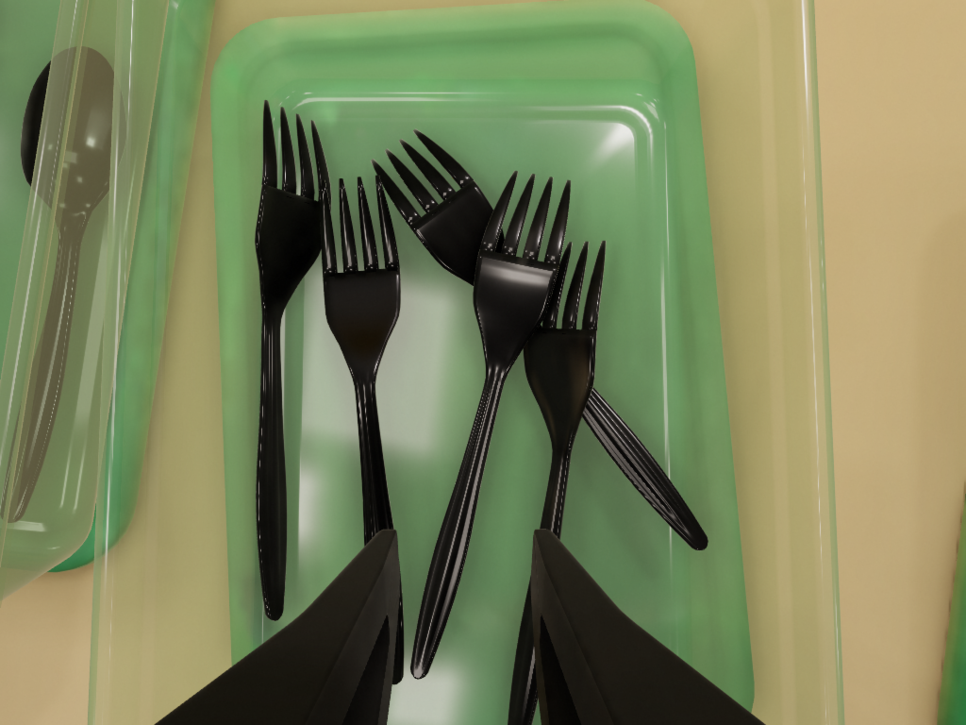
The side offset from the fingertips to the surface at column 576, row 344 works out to 3cm right.
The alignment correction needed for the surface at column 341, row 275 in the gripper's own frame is 4cm left and 2cm up.
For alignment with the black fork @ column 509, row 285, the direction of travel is right.
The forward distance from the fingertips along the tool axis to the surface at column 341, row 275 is 9cm.
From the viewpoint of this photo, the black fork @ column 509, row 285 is 18cm away.
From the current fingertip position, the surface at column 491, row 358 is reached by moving 1cm right, 0cm up and 8cm forward.
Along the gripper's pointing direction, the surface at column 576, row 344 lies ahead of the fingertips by 7cm.
